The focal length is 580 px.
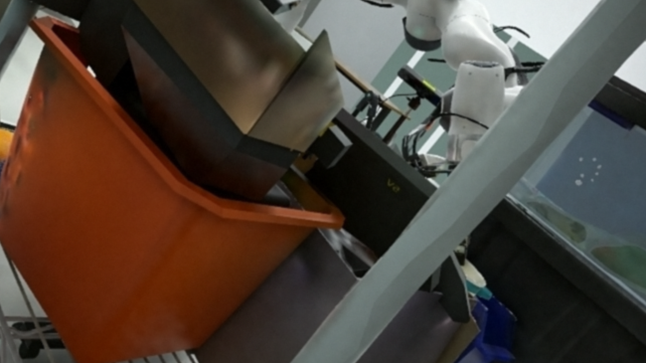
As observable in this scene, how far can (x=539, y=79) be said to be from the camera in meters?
0.257

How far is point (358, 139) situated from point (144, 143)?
234mm

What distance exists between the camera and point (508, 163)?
0.847 feet

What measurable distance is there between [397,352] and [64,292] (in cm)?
37.1

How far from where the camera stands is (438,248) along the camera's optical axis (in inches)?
10.63

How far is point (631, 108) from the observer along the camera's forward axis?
3.528 ft

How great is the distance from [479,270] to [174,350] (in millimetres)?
792

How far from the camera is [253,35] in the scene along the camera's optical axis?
365 millimetres

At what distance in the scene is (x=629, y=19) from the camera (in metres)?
0.242

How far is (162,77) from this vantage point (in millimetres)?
418

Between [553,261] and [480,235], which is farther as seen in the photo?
[480,235]

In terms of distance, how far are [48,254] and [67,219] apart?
1.74 inches

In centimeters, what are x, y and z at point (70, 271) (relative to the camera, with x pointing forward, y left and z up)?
(50.2, 22.2, -7.9)

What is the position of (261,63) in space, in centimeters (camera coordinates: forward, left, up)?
(36.1, 3.8, 7.2)

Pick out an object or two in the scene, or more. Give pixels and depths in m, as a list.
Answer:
- dark lid (630, 105): 1.079 m
- orange basket (182, 260): 0.464 m

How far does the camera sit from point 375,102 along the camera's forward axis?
66.15 inches

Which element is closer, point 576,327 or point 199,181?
point 199,181

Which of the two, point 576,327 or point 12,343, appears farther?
point 576,327
